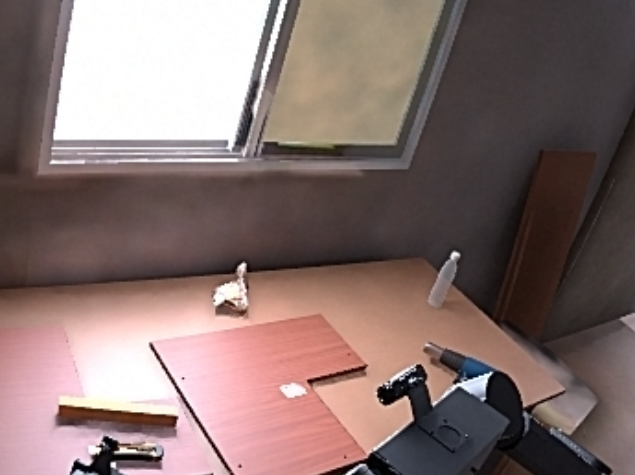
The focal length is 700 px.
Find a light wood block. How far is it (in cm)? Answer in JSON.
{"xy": [150, 411], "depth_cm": 146.4}
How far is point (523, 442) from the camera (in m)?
1.155
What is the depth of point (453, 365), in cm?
191.6
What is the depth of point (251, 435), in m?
1.528
